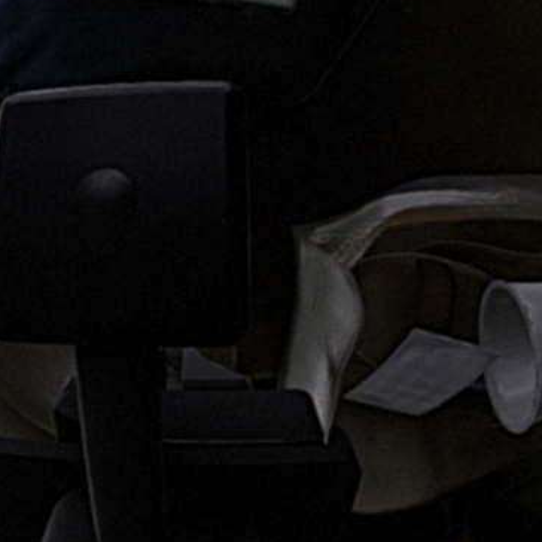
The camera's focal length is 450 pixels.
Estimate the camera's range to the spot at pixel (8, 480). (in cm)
9 centimeters
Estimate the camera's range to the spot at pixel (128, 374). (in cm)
6 centimeters
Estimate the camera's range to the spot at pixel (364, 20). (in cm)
23 centimeters
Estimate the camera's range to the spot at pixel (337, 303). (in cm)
26 centimeters
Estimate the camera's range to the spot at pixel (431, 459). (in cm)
31 centimeters
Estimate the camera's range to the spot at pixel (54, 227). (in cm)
6 centimeters
